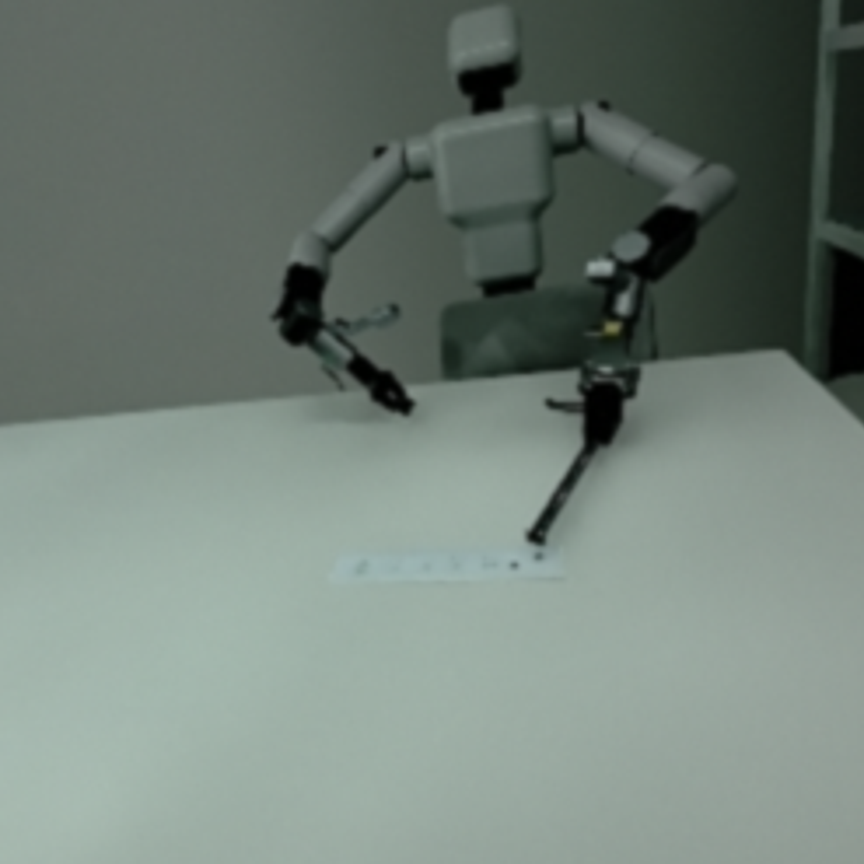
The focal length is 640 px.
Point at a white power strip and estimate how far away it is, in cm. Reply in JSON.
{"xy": [449, 564], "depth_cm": 82.9}
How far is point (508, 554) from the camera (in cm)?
82.6
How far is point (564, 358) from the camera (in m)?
1.36
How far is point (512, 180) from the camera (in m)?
1.41
